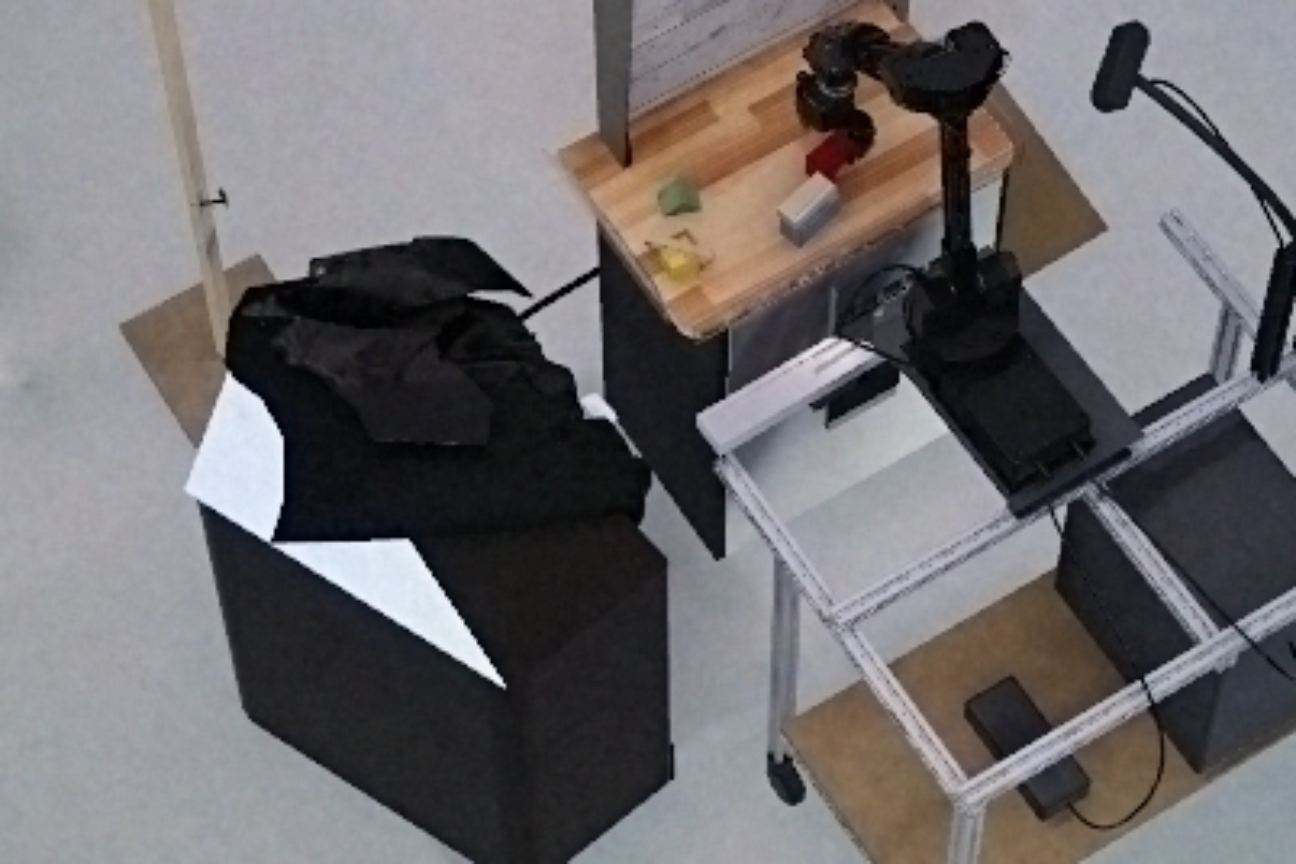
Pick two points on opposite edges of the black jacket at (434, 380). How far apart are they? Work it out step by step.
Physical size ~ 30.9 cm
Edges: (424, 235), (445, 538)
Apparent size = sqrt((445 - 424)**2 + (538 - 235)**2) = 304 px
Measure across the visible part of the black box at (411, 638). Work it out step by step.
Physical size ~ 49.7 cm
Edges: (213, 569), (669, 730)
Apparent size = sqrt((669 - 213)**2 + (730 - 569)**2) = 484 px
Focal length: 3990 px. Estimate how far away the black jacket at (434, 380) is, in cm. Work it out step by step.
Distance = focal length * physical size / apparent size = 3990 * 30.9 / 304 = 405.6 cm
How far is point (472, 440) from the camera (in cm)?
378.0
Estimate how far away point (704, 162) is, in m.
3.965
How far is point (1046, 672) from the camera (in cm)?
404.5
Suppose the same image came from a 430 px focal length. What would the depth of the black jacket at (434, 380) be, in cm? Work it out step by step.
Distance = focal length * physical size / apparent size = 430 * 30.9 / 304 = 43.7 cm
